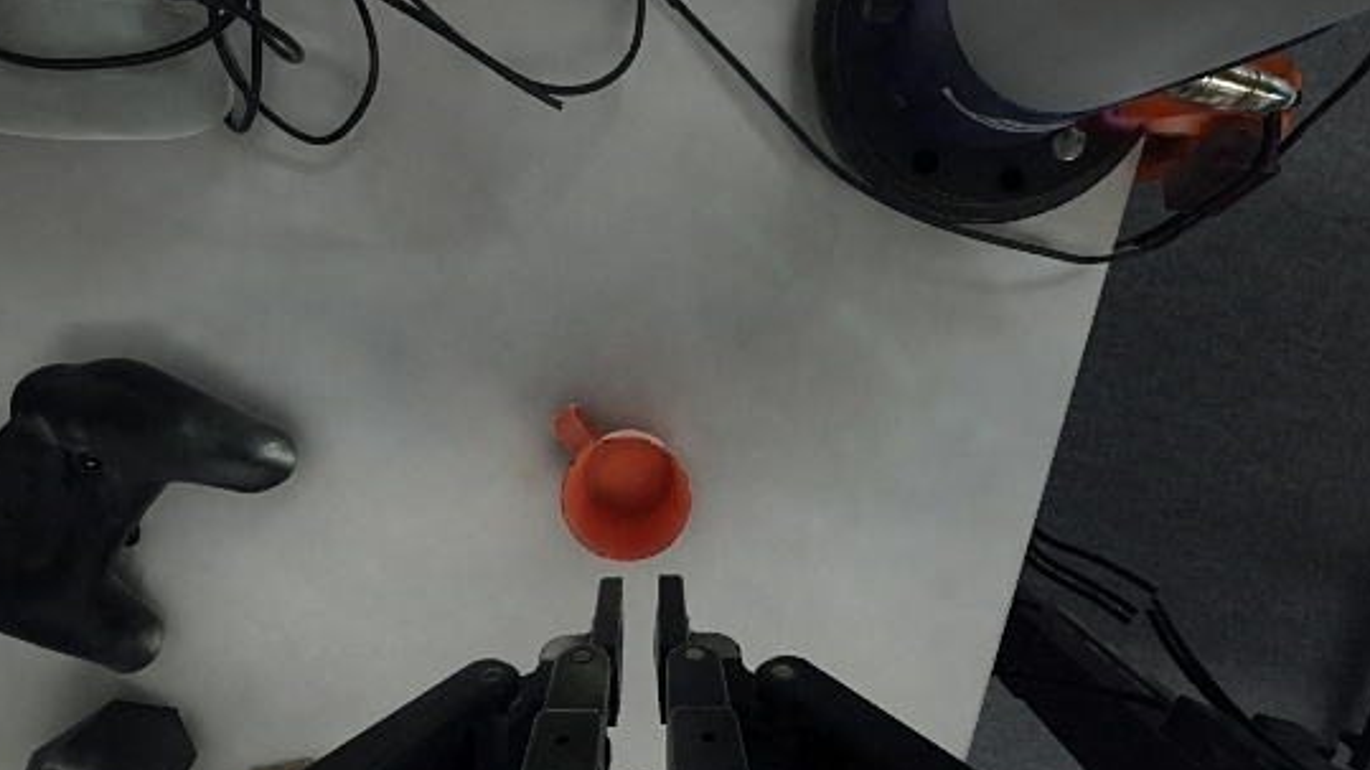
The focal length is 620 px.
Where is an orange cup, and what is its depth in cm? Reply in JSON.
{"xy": [626, 476], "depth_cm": 31.5}
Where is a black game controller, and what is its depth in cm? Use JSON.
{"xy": [13, 552], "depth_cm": 27.4}
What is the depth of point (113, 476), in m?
0.272
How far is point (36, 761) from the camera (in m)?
0.295
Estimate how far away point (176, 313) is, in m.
0.304
